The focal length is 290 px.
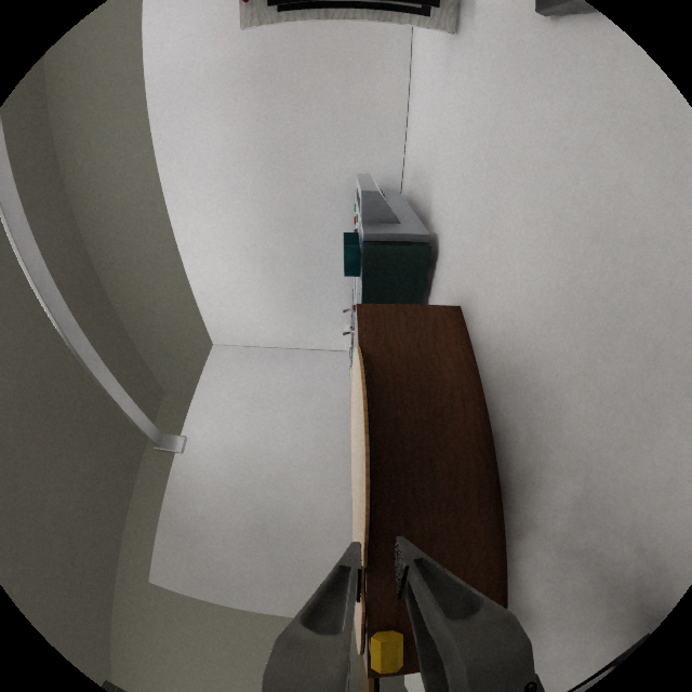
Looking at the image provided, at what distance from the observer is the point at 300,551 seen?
0.40 metres

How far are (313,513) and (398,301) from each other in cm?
39.2

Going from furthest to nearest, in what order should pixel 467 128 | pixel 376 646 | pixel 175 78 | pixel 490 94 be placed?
pixel 175 78
pixel 467 128
pixel 490 94
pixel 376 646

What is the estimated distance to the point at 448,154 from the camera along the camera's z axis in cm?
23.7

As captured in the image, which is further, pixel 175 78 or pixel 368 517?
pixel 175 78

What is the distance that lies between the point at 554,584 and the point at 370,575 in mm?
107

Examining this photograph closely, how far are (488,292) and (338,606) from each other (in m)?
0.21

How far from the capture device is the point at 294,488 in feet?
1.61

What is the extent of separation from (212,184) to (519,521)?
62.0 centimetres

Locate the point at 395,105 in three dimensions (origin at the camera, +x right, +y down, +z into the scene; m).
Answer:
(0.079, -0.386, 0.348)

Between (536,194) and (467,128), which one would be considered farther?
(467,128)

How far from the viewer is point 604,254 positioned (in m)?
0.08

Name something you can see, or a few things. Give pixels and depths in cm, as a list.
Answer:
- control box [383,277]: 32.1 cm

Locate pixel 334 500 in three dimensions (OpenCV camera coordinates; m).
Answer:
(-0.021, 0.282, 0.479)

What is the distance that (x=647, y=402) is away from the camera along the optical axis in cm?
6.2

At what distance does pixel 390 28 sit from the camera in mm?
246

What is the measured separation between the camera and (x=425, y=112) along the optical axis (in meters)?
0.28

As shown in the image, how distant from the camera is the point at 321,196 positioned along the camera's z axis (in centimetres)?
46.8
